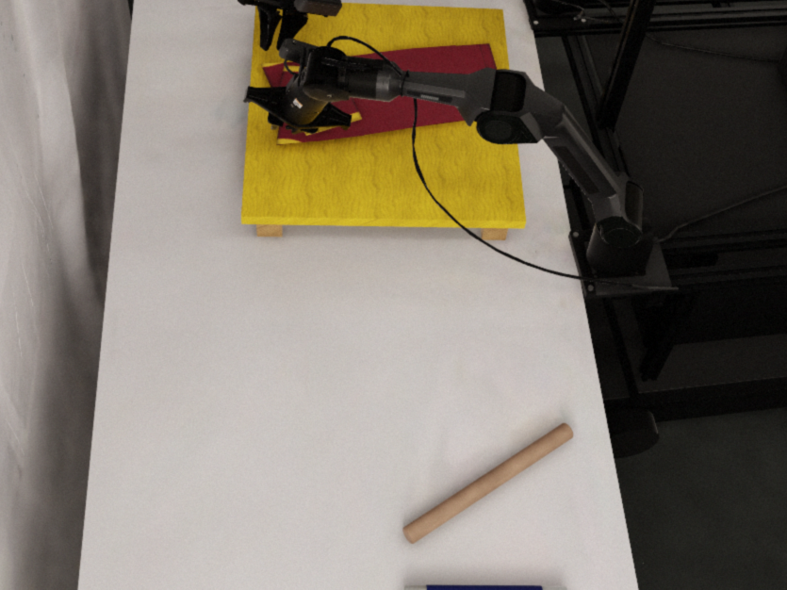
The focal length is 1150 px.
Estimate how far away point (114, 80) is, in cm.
254.5
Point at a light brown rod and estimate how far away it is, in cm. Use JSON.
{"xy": [514, 466], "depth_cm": 163.6}
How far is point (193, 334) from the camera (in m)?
1.730
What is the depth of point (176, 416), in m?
1.649
